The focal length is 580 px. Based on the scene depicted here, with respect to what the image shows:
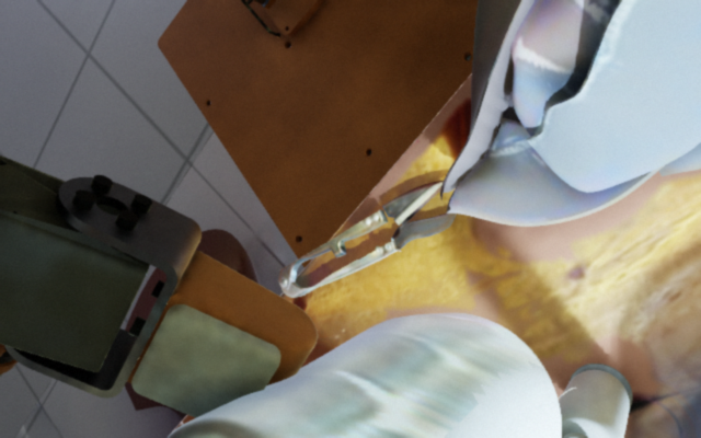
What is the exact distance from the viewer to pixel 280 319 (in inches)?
4.81

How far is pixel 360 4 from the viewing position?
834 mm

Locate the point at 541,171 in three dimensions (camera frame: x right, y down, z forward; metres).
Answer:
(0.078, -0.020, 0.239)

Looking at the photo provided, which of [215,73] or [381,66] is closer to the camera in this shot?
[381,66]

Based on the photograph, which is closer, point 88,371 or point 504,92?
point 88,371

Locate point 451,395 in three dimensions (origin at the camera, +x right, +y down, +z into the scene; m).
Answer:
(0.022, 0.039, 0.128)

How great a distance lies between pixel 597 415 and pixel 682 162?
3.94 inches

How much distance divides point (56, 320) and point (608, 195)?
194 millimetres

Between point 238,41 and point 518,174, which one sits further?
point 238,41

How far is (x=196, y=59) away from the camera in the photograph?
0.989 m

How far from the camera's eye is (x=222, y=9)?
957 mm

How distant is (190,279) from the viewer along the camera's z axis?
0.117m

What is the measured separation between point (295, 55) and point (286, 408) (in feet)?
2.754

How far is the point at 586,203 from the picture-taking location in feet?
0.746

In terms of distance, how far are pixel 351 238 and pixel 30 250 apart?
0.201 meters

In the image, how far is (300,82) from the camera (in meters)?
0.889

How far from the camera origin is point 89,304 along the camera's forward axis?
4.39 inches
